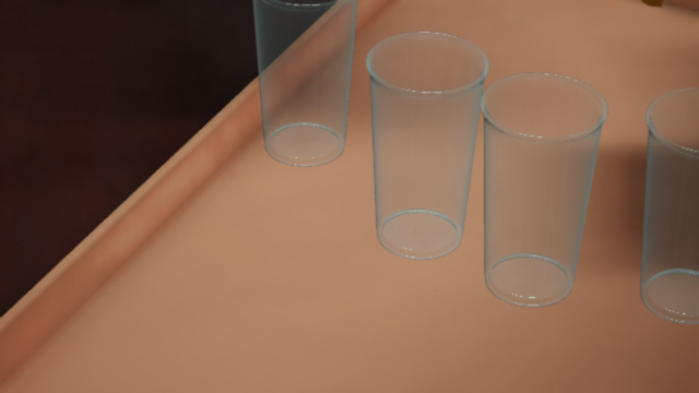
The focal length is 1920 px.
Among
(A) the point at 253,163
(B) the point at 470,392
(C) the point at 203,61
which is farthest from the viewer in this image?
(C) the point at 203,61

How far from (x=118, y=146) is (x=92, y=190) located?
0.024 metres

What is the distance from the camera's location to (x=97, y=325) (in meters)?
0.489

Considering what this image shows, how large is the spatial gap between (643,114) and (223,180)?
13.1 centimetres

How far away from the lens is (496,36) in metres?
0.617

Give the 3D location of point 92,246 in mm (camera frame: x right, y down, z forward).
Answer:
(-67, 13, 500)

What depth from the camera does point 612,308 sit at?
499mm

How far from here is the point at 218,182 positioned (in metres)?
0.544

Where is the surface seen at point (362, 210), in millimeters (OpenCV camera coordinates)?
(4, 4, 534)

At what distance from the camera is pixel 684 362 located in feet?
1.578

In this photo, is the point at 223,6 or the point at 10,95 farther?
the point at 223,6

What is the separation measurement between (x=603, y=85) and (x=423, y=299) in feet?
0.410

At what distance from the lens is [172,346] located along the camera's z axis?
1.584 feet

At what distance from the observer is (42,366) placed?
476 mm

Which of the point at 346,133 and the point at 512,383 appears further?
the point at 346,133

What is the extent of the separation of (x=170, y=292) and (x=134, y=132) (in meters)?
0.083

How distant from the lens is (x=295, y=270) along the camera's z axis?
0.511m
